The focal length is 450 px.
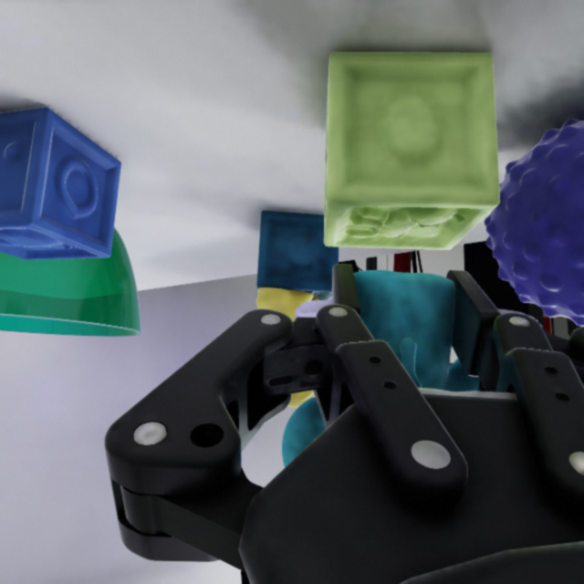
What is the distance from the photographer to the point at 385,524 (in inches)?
2.65

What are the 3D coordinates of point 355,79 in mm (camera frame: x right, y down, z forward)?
(22, -72, 155)

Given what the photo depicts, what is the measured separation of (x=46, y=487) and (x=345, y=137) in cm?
81.2

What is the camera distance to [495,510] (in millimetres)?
70

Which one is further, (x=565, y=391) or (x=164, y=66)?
(x=164, y=66)

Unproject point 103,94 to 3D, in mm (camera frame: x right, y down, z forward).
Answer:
(-77, -81, 185)

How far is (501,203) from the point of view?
0.19 meters

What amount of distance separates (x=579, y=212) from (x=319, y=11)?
109mm

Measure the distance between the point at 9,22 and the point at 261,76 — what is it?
0.08 meters

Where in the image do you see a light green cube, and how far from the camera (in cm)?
(408, 176), 14.7 cm

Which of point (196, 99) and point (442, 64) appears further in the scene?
point (196, 99)

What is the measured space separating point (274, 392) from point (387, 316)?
49 millimetres

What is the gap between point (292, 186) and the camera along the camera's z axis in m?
0.27

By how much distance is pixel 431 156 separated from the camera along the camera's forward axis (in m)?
0.15

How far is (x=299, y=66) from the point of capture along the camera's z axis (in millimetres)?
163

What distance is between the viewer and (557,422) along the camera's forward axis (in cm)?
8.0

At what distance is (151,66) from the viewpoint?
0.17 m

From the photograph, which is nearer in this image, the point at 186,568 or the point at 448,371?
the point at 448,371
